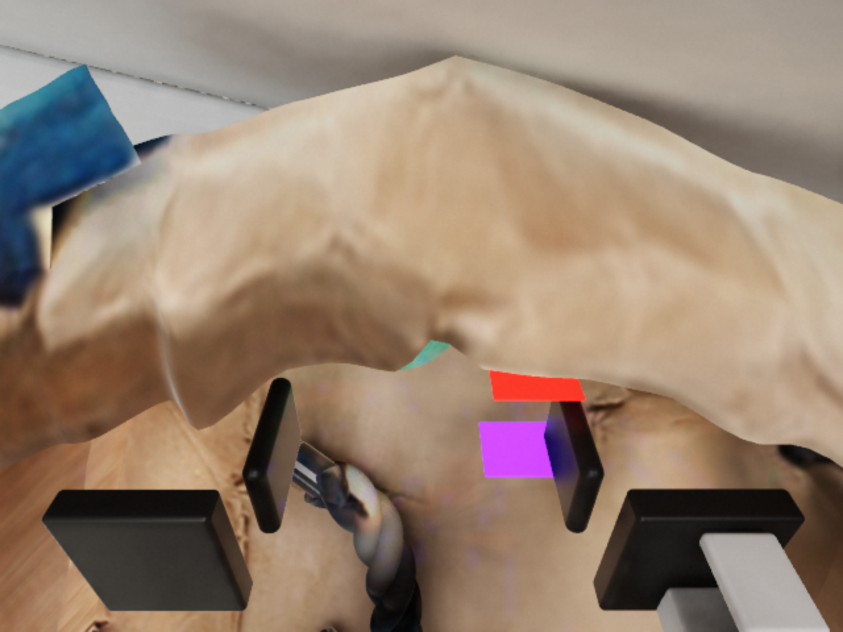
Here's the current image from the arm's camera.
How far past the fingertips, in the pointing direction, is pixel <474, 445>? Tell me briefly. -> 31 millimetres ahead.
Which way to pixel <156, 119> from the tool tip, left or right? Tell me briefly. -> The answer is left.
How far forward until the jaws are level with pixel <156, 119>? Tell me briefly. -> Looks like 97 millimetres.
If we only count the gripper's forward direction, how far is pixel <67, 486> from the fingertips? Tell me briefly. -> Roughly 14 millimetres ahead of the tips.
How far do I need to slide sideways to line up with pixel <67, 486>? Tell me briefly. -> It's 108 millimetres left.
